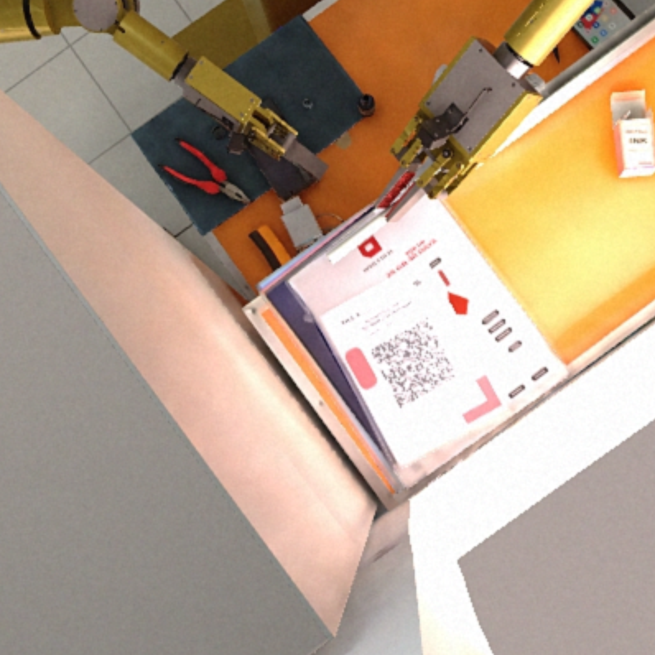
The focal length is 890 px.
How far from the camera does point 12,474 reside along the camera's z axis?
418 millimetres

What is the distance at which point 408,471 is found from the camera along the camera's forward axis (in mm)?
1063

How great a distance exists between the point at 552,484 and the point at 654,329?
215 mm

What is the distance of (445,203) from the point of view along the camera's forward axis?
1.105 metres

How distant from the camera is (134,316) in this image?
50.6cm

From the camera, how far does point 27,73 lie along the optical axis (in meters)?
2.419

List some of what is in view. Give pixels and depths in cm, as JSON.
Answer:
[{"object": "papers", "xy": [379, 458], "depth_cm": 107.2}, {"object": "notice", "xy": [422, 356], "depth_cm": 107.7}, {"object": "leaflet", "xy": [506, 351], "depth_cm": 107.0}, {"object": "small ink box", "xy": [632, 112], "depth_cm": 109.6}]

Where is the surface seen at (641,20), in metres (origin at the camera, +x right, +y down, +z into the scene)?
(0.388, -0.380, 1.110)

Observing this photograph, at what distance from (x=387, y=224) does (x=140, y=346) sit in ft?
2.215

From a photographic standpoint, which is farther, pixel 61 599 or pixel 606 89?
pixel 606 89

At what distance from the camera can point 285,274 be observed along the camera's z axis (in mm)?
1110

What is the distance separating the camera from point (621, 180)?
42.86 inches

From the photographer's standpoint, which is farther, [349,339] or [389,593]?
[349,339]

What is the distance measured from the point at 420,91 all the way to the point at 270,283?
514mm

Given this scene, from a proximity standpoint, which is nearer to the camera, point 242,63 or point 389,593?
point 389,593

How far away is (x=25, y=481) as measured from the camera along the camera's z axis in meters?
0.417

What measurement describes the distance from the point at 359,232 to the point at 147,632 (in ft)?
2.309

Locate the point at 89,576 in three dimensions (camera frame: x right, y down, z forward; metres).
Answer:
(-0.109, 0.115, 0.409)
